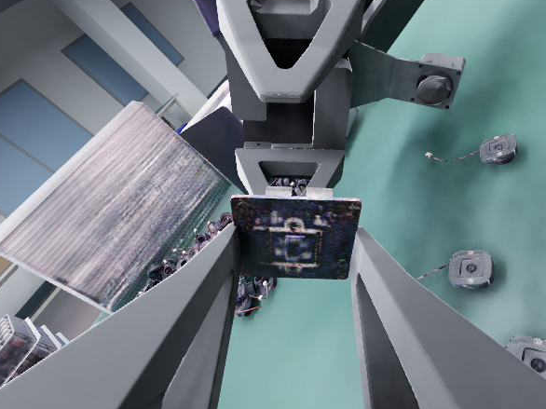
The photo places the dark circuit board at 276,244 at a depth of 11.0cm.
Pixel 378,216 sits 31.2cm from the camera.
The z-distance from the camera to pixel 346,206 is 9.6cm.
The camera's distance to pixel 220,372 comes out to 9.6cm.
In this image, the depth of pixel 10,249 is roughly 45.1cm.
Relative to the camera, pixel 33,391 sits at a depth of 4.7cm.
